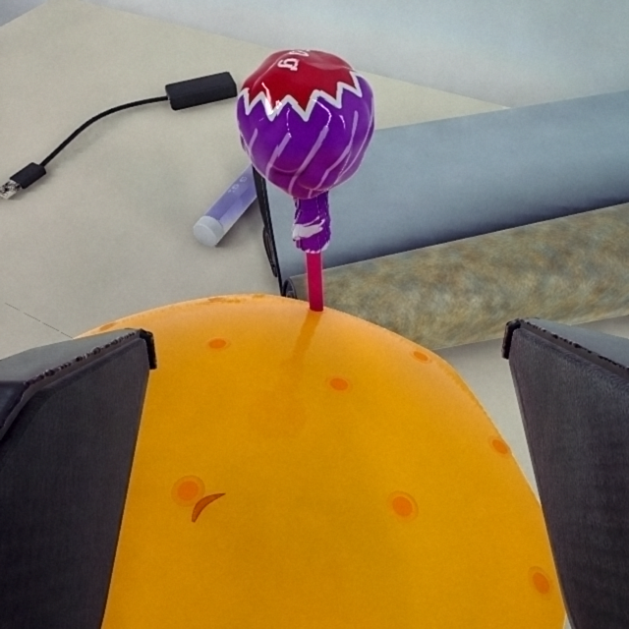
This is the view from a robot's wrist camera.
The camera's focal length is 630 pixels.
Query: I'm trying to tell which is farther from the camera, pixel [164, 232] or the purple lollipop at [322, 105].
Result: pixel [164, 232]
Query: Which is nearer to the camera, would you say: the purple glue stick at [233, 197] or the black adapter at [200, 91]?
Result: purple glue stick
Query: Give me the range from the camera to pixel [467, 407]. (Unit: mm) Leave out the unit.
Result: 148
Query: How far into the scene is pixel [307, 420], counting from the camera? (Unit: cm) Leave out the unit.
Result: 12.7
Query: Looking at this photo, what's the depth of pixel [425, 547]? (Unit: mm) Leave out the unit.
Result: 115
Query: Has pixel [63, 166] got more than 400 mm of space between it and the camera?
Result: yes
